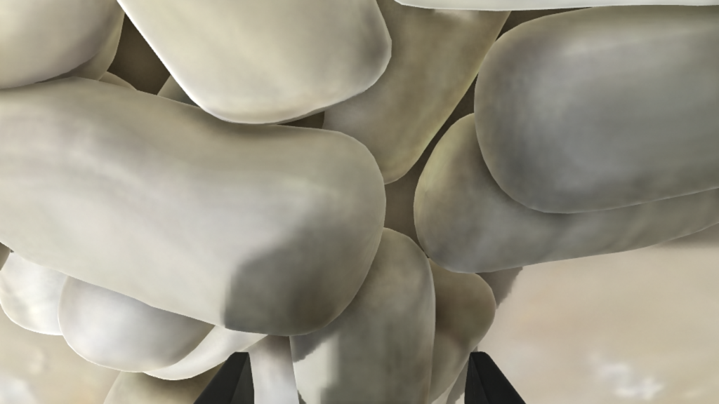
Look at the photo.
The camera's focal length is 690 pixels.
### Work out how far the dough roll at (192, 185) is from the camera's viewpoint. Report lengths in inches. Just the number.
3.4

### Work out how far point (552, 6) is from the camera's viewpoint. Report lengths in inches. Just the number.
3.2

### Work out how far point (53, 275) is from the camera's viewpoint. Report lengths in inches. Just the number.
5.2

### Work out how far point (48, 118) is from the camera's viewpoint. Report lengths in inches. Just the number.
3.6

